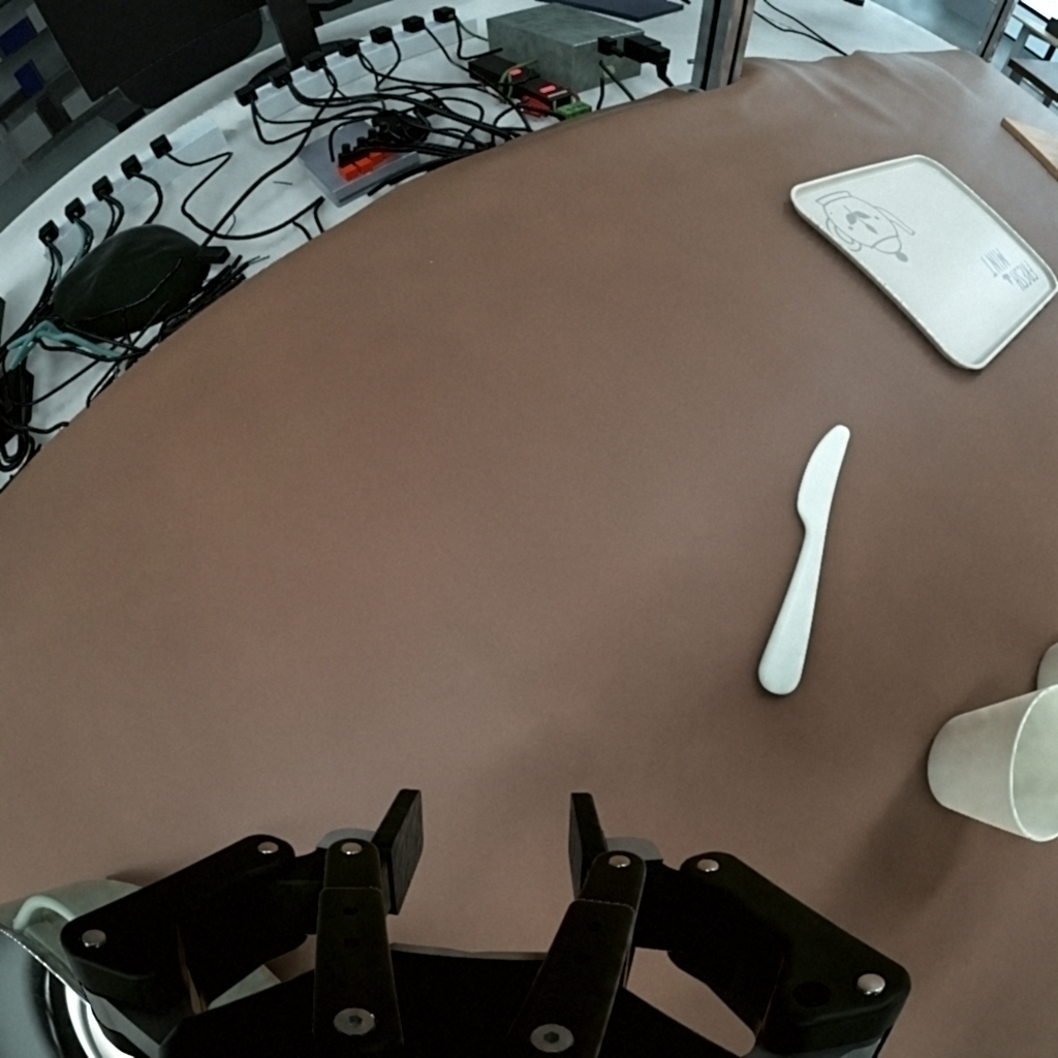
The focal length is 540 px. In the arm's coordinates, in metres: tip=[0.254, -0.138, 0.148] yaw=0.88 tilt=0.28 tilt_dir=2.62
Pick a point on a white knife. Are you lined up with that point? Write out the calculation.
White knife: pixel (788, 656)
Where the gripper would land: (518, 776)
Offset right in the picture ≈ 0.139 m
Offset up in the picture ≈ 0.056 m
Picture right, in the arm's axes = (cos(yaw), sin(yaw)) = (cos(0.88), sin(0.88)) = (0.637, 0.771)
Picture up, in the arm's axes = (-sin(yaw), cos(yaw)) = (-0.771, 0.637)
Move = offset right × picture right + offset up × picture up = 0.139 × (0.637, 0.771) + 0.056 × (-0.771, 0.637) = (0.045, 0.143) m
New position = tip + move = (0.254, -0.138) + (0.045, 0.143) = (0.299, 0.005) m
Length of the move = √(0.045² + 0.143²) = 0.150 m
Lined up (within 0.02 m)? 0.150 ≥ 0.02, so no
